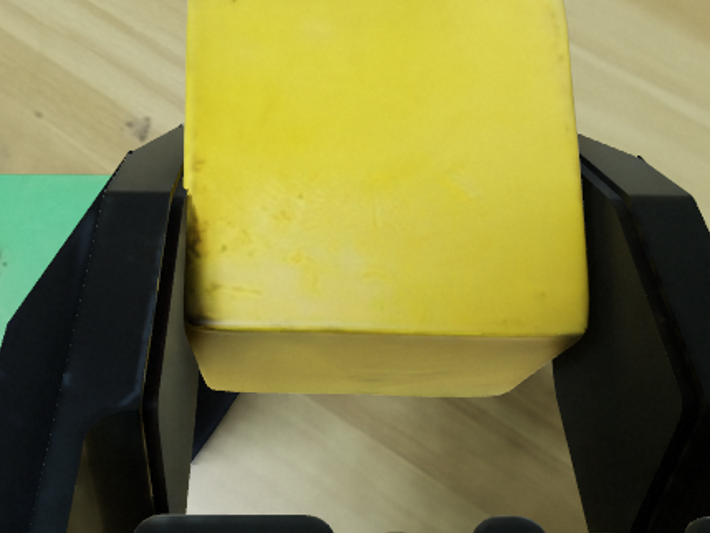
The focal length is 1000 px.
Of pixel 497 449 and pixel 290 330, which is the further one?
pixel 497 449

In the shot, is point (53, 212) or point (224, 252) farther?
point (53, 212)

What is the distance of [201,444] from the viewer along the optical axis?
0.234m

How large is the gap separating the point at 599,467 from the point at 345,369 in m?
0.030

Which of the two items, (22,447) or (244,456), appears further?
(244,456)

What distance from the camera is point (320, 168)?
0.097 meters

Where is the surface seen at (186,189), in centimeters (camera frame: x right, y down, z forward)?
(-1.6, -0.7, 9.5)

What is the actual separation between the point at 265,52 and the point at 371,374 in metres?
0.039

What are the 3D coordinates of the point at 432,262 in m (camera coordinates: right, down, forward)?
(0.007, 0.000, 0.095)

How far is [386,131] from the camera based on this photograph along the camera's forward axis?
98 millimetres

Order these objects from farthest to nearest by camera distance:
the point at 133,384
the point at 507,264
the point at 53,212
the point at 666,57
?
the point at 666,57
the point at 53,212
the point at 507,264
the point at 133,384

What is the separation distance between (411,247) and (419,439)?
0.489 feet

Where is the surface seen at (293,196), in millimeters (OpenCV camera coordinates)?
(-6, -7, 96)

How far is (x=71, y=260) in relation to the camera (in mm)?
92

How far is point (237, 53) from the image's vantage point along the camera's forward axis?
9.9 cm

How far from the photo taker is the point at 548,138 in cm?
9.9

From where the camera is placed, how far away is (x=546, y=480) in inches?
9.33

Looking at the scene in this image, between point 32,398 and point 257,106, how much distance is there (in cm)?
3.6

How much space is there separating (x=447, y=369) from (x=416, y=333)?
2.0 cm

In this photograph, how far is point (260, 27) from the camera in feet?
0.329

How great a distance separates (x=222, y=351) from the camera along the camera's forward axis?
0.102 meters

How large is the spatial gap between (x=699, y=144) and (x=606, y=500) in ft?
0.617

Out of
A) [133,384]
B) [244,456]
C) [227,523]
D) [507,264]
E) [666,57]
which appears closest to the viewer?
[227,523]
